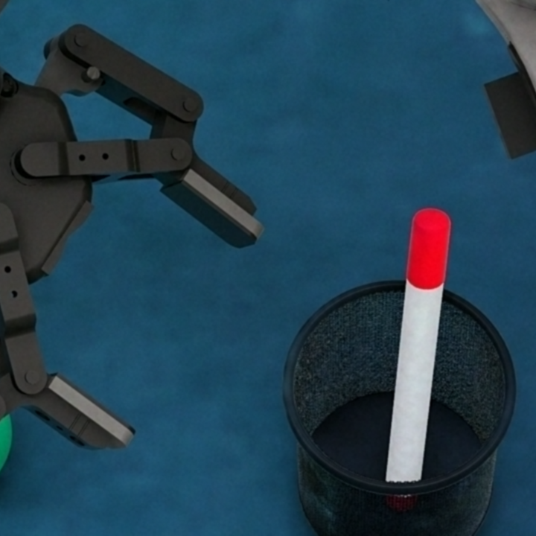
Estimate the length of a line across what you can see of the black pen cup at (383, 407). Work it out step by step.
True size ≈ 8.7 cm
Edge pixels: (284, 407), (514, 407)
Size in pixels = 514 − 284 = 230 px
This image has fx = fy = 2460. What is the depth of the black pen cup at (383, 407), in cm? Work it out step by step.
Depth = focal length × true size ÷ size in pixels = 2460 × 8.7 ÷ 230 = 93.1 cm
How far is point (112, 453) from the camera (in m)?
1.04
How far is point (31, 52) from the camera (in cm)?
113.4
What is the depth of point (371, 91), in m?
1.11
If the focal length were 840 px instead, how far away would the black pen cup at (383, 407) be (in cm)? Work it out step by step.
Depth = focal length × true size ÷ size in pixels = 840 × 8.7 ÷ 230 = 31.8 cm
